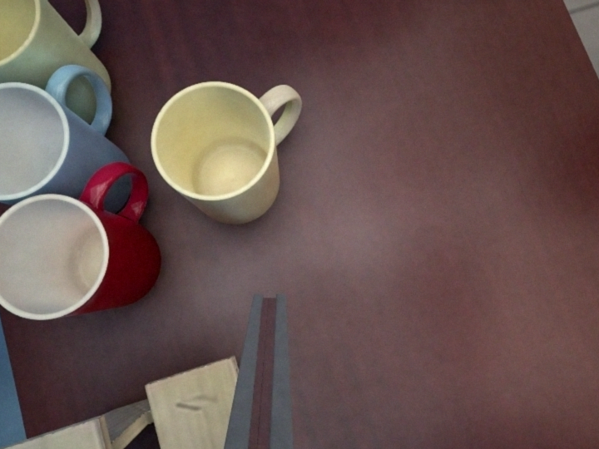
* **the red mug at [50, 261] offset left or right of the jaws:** Left 0.18 meters.
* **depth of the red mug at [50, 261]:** 0.28 meters.
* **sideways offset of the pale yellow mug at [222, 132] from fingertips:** Left 0.05 meters.
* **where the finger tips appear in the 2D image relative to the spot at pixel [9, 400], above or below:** Above.
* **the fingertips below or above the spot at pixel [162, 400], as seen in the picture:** Above.
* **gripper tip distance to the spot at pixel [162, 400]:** 0.17 meters.
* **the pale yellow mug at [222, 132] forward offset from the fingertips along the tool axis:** 0.21 meters.
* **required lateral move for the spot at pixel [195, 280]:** Left.
